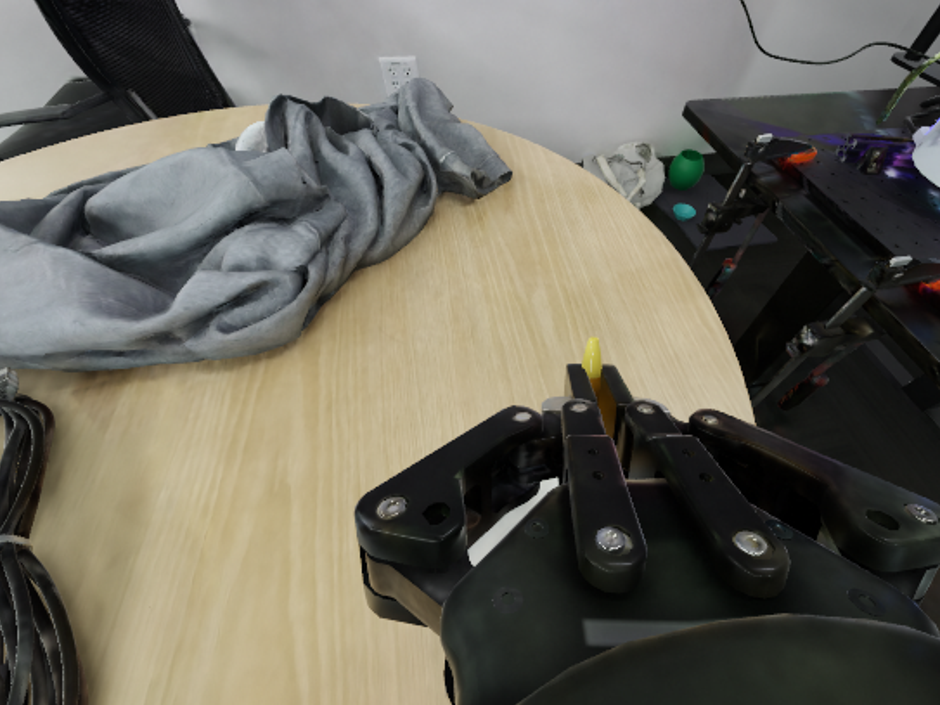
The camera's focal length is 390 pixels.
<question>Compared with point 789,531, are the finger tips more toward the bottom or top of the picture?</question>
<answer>Top.</answer>
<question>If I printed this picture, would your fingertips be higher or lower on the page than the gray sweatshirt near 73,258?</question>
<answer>Lower.</answer>
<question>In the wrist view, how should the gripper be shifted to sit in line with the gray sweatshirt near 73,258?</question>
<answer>37 centimetres left, 3 centimetres up.</answer>
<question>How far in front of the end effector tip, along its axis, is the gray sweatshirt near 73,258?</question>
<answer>15 centimetres.</answer>
